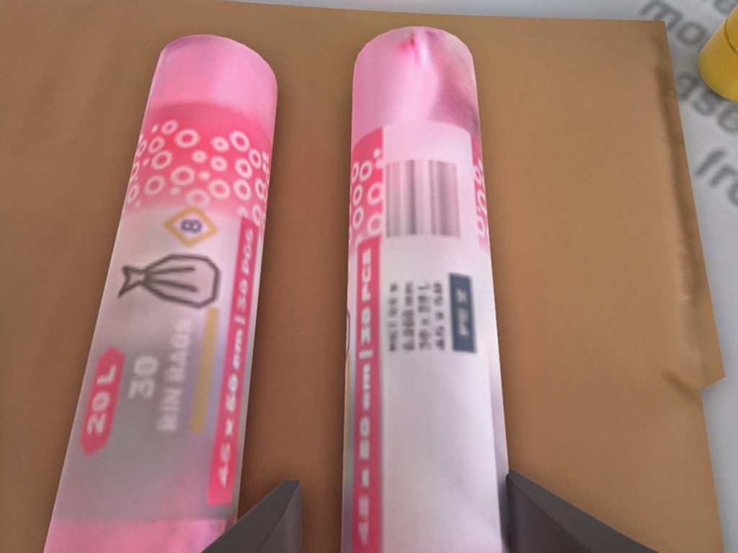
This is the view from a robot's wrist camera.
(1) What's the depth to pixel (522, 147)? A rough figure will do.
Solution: Somewhere near 13 cm.
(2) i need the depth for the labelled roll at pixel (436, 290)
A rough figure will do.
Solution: I'd estimate 9 cm.
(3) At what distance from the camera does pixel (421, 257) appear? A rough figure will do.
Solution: Roughly 9 cm.
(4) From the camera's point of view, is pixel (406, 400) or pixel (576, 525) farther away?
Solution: Pixel (406, 400) is farther.
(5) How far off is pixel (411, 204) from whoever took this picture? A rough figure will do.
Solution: Around 9 cm.
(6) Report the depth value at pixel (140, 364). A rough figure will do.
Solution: Roughly 8 cm from the viewpoint.
